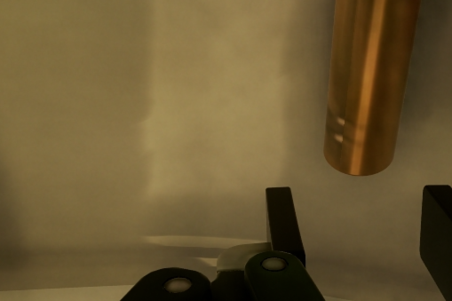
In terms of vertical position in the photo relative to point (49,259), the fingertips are further up.
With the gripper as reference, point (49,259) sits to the left.
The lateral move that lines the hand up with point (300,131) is 0.01 m to the left.
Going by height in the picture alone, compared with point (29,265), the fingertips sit higher.
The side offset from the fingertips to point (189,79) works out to 0.05 m to the left.
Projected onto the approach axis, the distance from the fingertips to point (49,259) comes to 0.08 m.
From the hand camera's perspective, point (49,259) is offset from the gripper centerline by 0.06 m down.
